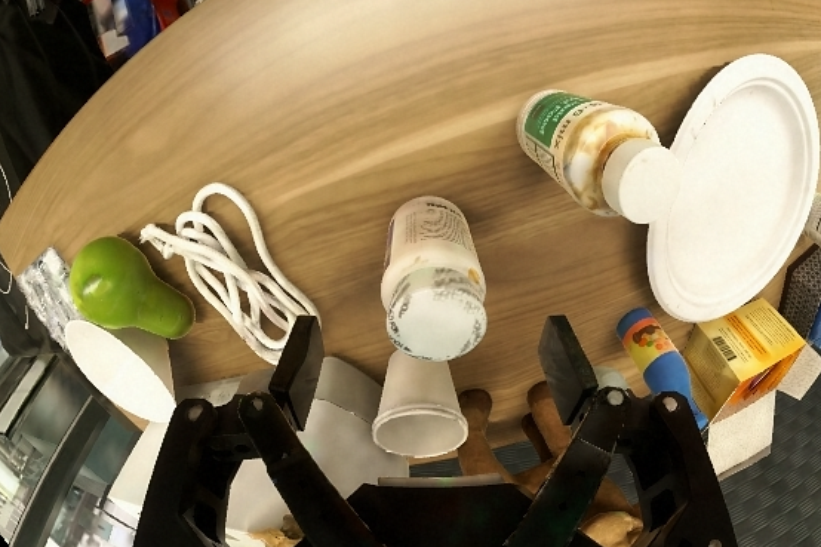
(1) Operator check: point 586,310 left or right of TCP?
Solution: right
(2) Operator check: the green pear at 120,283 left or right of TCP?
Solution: left
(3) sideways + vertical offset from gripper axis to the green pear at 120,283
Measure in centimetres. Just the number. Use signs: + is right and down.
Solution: (-19.9, 1.8)
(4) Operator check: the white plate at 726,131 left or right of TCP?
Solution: right
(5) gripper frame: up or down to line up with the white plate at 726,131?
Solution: up
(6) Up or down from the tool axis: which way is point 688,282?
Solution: down
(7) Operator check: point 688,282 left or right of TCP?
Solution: right
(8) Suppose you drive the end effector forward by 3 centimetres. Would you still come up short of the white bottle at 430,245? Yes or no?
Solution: no
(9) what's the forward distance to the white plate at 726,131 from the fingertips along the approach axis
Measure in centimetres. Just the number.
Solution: 7.8
